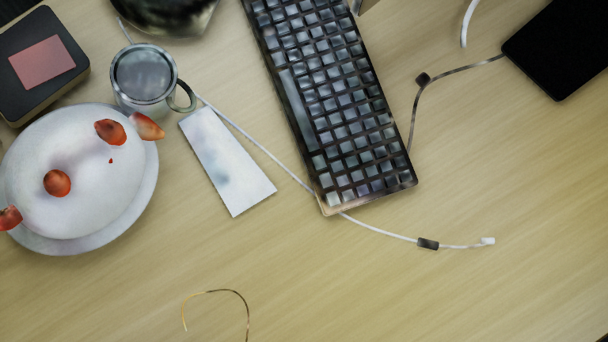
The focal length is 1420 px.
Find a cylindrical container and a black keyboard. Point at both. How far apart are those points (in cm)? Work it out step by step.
Cylindrical container: pixel (134, 90), depth ≈ 168.6 cm
Black keyboard: pixel (333, 129), depth ≈ 180.7 cm
Difference across the image ≈ 24.4 cm
Depth difference = 180.7 - 168.6 = 12.1 cm
Distance = √(difference across the image² + depth difference²) = √(24.4² + 12.1²) = 27.2 cm
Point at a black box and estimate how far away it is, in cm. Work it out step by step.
Pixel: (28, 59)
Edges: (3, 31), (55, 100)
Size in the image = √((55 - 3)² + (100 - 31)²) = 86 px
Real size ≈ 10.5 cm
Depth = focal length · real size / size in the image = 1420 · 10.5 / 86 = 173.4 cm
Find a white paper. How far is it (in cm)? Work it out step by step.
Pixel: (241, 175)
Edges: (197, 109), (255, 204)
Size in the image = √((255 - 197)² + (204 - 109)²) = 111 px
Real size ≈ 14.2 cm
Depth = focal length · real size / size in the image = 1420 · 14.2 / 111 = 181.7 cm
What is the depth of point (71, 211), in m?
1.610
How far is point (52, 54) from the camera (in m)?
1.751
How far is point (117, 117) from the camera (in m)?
1.648
